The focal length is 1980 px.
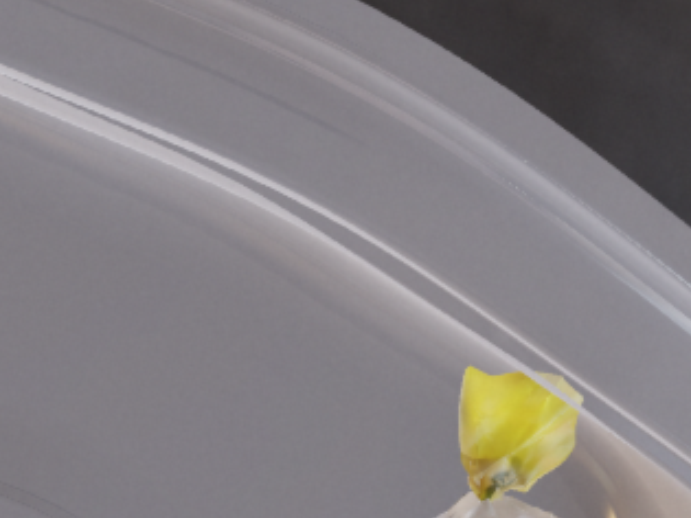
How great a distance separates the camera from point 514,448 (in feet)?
0.65

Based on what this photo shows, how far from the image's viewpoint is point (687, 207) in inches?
7.97

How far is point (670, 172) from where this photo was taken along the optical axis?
20.1 cm

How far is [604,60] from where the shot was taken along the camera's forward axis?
0.649ft

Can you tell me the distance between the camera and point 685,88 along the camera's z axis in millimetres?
199

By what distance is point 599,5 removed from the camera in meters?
0.20
